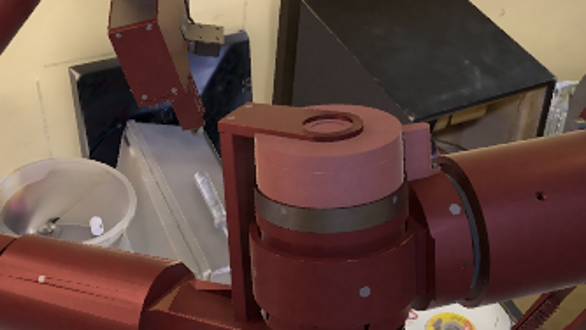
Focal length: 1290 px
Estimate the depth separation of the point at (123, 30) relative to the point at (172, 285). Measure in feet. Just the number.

0.7

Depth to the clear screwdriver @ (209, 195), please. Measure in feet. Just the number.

4.3

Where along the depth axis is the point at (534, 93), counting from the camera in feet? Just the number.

4.1

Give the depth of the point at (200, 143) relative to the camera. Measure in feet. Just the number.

4.6

